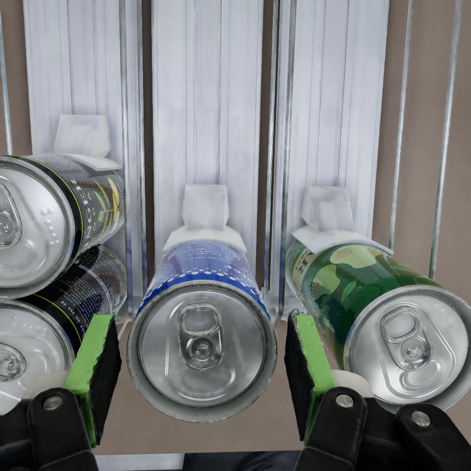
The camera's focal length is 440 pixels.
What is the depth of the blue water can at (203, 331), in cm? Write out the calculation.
Actual size ≈ 5.2 cm
Endpoints: (126, 363), (266, 307)
Size in pixels = √((266 - 126)² + (363 - 307)²) = 151 px
Depth = focal length × actual size / size in pixels = 440 × 5.2 / 151 = 15.2 cm
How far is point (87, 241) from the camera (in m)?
0.177
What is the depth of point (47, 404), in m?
0.112
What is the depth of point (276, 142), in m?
0.272
